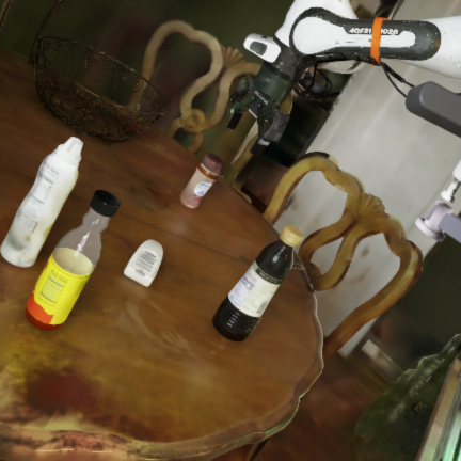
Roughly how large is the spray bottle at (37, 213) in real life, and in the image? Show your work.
Physical size ≈ 20.8 cm
Opposite edges: (12, 264), (76, 137)
Size in pixels = √((76 − 12)² + (264 − 137)²) = 142 px
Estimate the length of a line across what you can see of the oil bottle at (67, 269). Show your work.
Physical size ≈ 5.5 cm
Opposite edges: (49, 259), (87, 280)
Size in pixels = √((87 − 49)² + (280 − 259)²) = 43 px
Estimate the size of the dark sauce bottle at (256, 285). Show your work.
Physical size ≈ 18.5 cm
Opposite edges: (224, 336), (285, 243)
Size in pixels = √((285 − 224)² + (336 − 243)²) = 111 px
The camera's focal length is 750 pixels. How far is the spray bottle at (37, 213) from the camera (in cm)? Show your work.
Depth = focal length × physical size / size in pixels = 750 × 20.8 / 142 = 109.9 cm
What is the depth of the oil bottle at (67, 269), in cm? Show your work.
Depth = focal length × physical size / size in pixels = 750 × 5.5 / 43 = 95.9 cm
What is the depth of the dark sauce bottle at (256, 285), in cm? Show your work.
Depth = focal length × physical size / size in pixels = 750 × 18.5 / 111 = 125.0 cm
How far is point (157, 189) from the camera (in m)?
1.553
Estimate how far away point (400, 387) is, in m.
2.218
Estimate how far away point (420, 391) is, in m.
2.141
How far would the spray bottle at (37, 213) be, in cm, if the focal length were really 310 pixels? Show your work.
Depth = focal length × physical size / size in pixels = 310 × 20.8 / 142 = 45.4 cm
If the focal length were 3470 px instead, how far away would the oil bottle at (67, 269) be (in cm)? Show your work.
Depth = focal length × physical size / size in pixels = 3470 × 5.5 / 43 = 443.8 cm
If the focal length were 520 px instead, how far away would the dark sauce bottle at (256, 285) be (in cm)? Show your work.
Depth = focal length × physical size / size in pixels = 520 × 18.5 / 111 = 86.7 cm
